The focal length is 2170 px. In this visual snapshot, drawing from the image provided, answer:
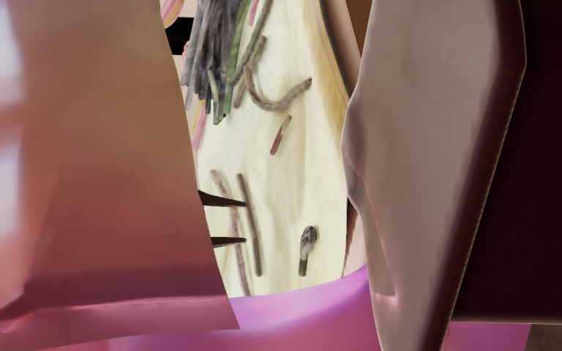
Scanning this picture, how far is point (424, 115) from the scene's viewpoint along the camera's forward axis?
1406mm

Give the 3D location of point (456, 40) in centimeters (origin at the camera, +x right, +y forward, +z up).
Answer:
(10.9, 134.1, 8.3)

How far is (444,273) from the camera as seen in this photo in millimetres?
1352

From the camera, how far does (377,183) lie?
1519 millimetres

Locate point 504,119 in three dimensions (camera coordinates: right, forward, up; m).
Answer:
(0.131, 1.273, 0.033)

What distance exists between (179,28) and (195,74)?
0.302 meters

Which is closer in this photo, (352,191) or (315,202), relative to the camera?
(352,191)

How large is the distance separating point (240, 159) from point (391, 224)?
0.686 m

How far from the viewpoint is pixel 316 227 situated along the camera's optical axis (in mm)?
1807

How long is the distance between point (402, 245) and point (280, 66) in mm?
555

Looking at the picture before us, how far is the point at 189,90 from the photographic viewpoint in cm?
221.3

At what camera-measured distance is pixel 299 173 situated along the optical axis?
6.164ft

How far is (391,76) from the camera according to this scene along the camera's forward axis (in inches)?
58.66

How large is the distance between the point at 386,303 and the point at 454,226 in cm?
16.1

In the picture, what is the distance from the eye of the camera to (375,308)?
151.5 cm

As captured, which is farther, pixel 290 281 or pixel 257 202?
pixel 257 202

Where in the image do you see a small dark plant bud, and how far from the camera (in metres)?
(306, 240), 1.804 metres

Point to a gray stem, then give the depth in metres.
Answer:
(283,103), 1.924 metres

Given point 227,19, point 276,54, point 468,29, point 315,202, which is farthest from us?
point 227,19

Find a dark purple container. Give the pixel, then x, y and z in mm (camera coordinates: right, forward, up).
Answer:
(443,78), at (102, 1367, 61)
